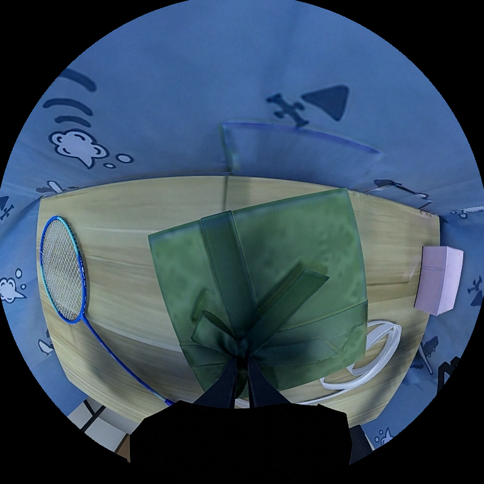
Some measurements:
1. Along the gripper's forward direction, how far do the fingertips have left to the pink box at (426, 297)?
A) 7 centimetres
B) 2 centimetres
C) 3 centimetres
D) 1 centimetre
A
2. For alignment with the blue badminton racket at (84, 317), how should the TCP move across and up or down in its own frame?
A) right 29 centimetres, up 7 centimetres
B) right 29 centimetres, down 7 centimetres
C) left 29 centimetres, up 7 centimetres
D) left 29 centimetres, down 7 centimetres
D
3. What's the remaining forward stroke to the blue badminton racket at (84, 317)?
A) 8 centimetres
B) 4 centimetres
A
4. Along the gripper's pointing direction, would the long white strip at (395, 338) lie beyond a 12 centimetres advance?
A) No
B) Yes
A
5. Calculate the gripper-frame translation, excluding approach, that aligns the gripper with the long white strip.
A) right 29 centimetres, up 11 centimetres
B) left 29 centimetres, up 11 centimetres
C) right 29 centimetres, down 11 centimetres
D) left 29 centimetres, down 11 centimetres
C
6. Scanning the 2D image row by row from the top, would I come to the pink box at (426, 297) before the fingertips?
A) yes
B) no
A
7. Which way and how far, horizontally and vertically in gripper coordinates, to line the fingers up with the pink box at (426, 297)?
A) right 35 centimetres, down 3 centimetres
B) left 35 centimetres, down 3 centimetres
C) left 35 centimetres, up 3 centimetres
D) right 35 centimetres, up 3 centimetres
A
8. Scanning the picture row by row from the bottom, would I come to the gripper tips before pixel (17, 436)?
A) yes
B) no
B
